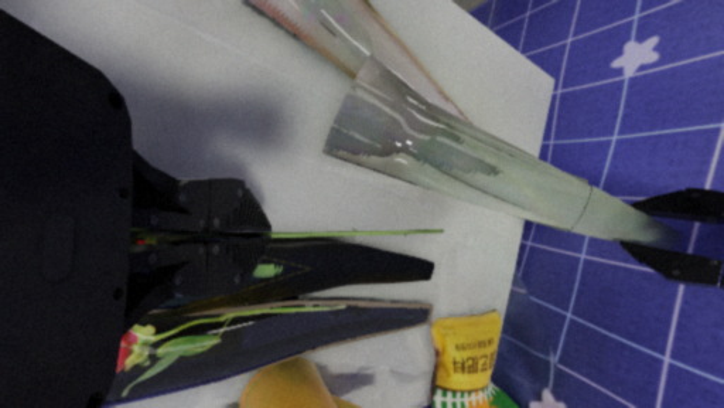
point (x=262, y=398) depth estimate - 28.4 centimetres
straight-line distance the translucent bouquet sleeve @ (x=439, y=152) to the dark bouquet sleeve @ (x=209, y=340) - 28.9 centimetres
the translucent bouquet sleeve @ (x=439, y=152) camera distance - 30.7 centimetres
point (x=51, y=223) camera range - 5.4 centimetres
